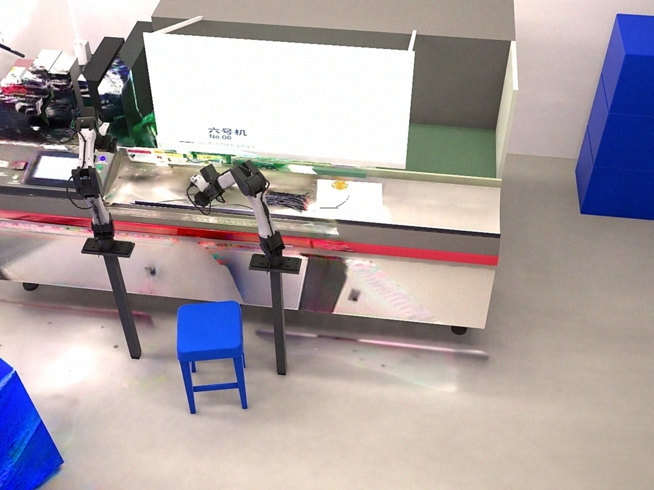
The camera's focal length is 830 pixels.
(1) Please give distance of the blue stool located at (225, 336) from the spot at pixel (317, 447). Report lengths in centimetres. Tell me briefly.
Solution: Around 66 cm.
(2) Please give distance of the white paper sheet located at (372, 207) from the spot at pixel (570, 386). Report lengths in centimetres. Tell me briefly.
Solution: Around 127 cm.
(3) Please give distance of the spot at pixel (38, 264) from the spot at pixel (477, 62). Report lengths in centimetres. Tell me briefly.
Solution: Around 229 cm.
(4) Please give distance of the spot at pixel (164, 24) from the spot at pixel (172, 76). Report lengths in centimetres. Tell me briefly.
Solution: Around 74 cm.
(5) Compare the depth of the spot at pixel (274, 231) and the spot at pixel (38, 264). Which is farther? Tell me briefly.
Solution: My answer is the spot at pixel (38, 264).
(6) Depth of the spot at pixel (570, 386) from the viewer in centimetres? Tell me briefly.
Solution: Its depth is about 391 cm.
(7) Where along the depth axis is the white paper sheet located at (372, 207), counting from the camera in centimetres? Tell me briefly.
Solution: 372 cm.
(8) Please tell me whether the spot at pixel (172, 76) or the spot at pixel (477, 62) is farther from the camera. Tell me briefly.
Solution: The spot at pixel (477, 62), I'd say.
